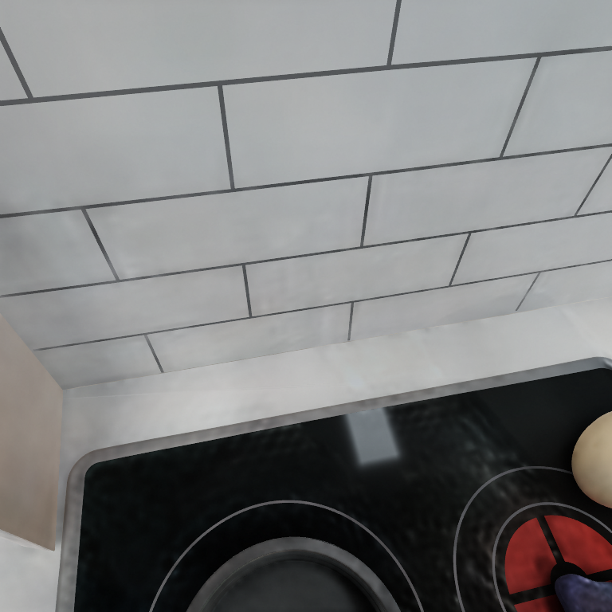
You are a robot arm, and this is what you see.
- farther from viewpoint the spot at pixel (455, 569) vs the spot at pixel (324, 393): The spot at pixel (324, 393).
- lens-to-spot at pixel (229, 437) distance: 21.4 cm.
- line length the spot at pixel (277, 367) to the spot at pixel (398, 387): 6.2 cm.
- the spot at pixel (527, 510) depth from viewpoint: 19.6 cm.
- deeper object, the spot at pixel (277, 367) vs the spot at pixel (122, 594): The spot at pixel (277, 367).
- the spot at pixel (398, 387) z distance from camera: 23.4 cm.
